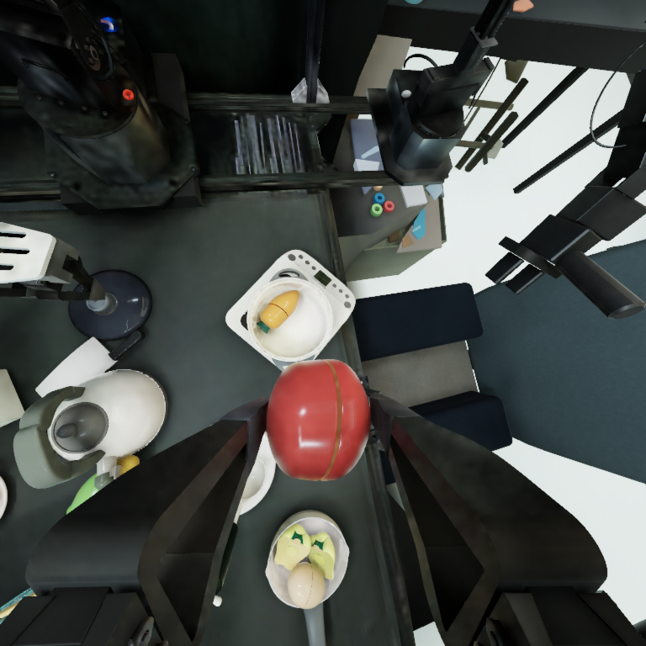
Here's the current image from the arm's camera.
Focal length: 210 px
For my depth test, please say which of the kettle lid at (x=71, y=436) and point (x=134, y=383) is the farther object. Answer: point (x=134, y=383)
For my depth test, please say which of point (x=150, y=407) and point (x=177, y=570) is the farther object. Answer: point (x=150, y=407)
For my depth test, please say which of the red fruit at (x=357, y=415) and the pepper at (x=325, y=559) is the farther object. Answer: pepper
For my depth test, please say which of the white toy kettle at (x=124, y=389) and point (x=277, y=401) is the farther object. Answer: white toy kettle at (x=124, y=389)
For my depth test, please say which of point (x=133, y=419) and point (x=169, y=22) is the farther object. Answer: point (x=169, y=22)
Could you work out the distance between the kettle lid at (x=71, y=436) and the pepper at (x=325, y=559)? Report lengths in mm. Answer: 371
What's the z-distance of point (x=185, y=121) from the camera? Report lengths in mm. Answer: 350
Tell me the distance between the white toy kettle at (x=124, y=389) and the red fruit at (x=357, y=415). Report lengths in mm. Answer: 348
